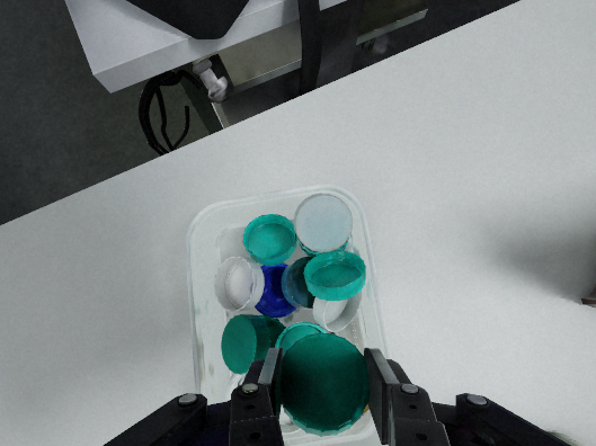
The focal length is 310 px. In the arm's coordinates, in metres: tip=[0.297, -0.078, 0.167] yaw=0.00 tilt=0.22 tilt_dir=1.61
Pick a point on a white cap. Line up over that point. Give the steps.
White cap: at (246, 293)
Spot straight below the gripper: (318, 346)
Gap right in the picture ~ -0.053 m
Gap up in the picture ~ 0.037 m
Picture right, in the arm's axes = (cos(yaw), sin(yaw)) = (cos(0.00), sin(0.00)) = (1.000, 0.000)
Picture up, in the arm's axes = (-sin(yaw), cos(yaw)) = (0.000, 1.000)
Move = gap right * picture right + gap up * picture up = -0.053 * (1.000, 0.000) + 0.037 * (0.000, 1.000) = (-0.053, 0.037) m
Target = tip + move = (0.297, -0.078) + (-0.053, 0.037) = (0.244, -0.041) m
Distance to move = sqrt((-0.053)**2 + 0.037**2) = 0.065 m
Lined up before the move (within 0.02 m)? 0.065 >= 0.02, so no
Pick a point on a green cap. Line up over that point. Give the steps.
Green cap: at (339, 283)
Spot straight below the gripper: (318, 346)
Gap right in the picture ~ 0.014 m
Gap up in the picture ~ 0.043 m
Picture right, in the arm's axes = (cos(yaw), sin(yaw)) = (cos(0.00), sin(0.00)) = (1.000, 0.000)
Picture up, in the arm's axes = (-sin(yaw), cos(yaw)) = (0.000, 1.000)
Move = gap right * picture right + gap up * picture up = 0.014 * (1.000, 0.000) + 0.043 * (0.000, 1.000) = (0.014, 0.043) m
Target = tip + move = (0.297, -0.078) + (0.014, 0.043) = (0.311, -0.035) m
Distance to move = sqrt(0.014**2 + 0.043**2) = 0.045 m
Lined up before the move (within 0.02 m)? 0.045 >= 0.02, so no
